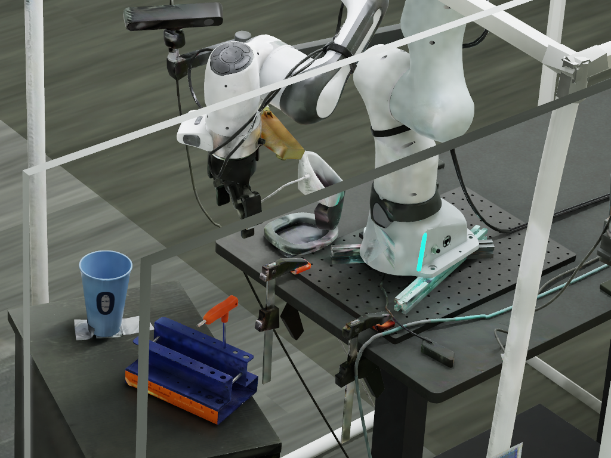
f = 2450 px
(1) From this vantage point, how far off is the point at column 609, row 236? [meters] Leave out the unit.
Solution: 3.89
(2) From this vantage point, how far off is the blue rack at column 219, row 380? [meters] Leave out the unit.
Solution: 4.02
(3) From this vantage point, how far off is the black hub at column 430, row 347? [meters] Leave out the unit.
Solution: 4.22
